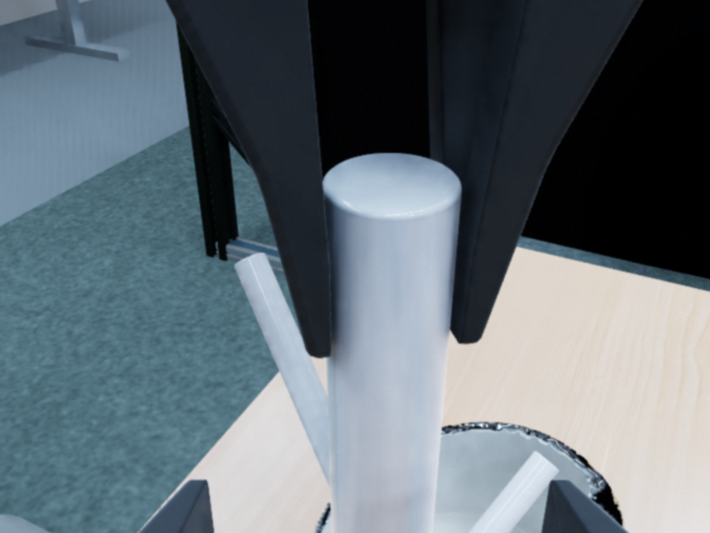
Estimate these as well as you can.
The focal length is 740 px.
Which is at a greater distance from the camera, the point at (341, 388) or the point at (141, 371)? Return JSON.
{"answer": "point at (141, 371)"}

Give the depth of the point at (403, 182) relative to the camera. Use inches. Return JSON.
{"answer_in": 4.2}

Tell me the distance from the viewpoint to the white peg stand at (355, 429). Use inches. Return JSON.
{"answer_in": 4.8}

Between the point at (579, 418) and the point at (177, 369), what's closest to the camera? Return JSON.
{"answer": "point at (579, 418)"}

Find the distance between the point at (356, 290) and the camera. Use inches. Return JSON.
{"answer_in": 4.2}

